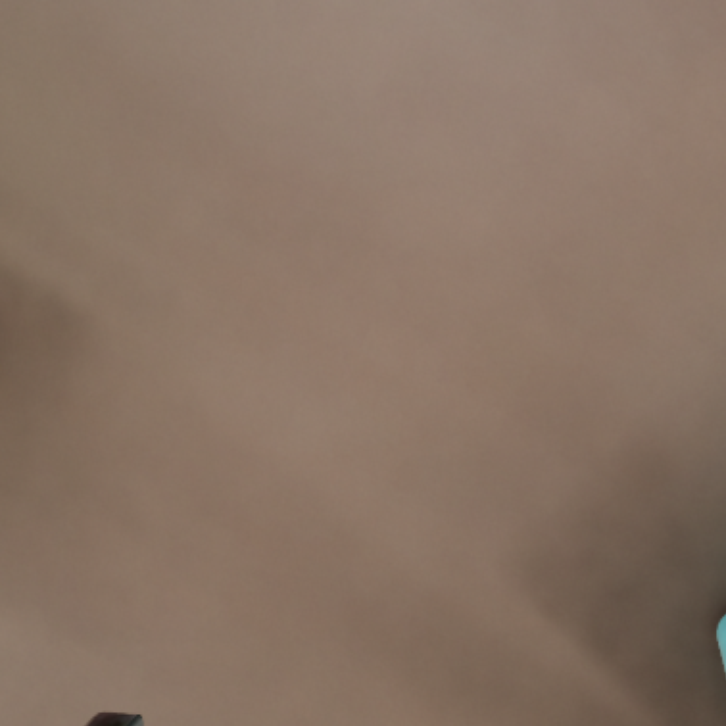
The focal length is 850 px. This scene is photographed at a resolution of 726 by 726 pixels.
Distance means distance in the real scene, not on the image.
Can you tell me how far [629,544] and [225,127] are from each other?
0.28 m

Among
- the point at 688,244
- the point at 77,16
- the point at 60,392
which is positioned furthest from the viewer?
the point at 60,392

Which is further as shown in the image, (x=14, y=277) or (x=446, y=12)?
(x=14, y=277)

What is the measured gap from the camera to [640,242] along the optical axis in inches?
15.46

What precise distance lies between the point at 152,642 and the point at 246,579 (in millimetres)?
66

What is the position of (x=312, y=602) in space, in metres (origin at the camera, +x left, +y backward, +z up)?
(0.026, -0.449, -0.126)

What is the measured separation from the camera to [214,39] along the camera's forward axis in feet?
1.35

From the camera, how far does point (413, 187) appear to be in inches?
15.99

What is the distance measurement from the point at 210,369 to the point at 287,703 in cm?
18.6

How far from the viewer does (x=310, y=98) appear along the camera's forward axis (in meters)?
0.41

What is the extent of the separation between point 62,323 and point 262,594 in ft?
0.56

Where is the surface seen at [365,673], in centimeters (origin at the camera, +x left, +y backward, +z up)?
(-0.2, -45.1, -16.5)

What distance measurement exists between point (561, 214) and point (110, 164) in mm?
218

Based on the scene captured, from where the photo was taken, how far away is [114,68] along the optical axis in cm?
42.1

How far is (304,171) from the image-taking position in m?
0.41

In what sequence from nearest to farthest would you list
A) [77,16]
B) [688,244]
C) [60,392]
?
[688,244], [77,16], [60,392]

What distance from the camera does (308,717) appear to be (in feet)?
1.51

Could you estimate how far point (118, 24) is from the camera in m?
0.42

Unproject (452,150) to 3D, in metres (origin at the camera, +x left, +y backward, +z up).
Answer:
(-0.042, -0.401, 0.099)

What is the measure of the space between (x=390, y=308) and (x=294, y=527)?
0.409 ft

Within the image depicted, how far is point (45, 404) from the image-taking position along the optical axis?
455 mm

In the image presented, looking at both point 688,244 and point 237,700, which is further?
point 237,700
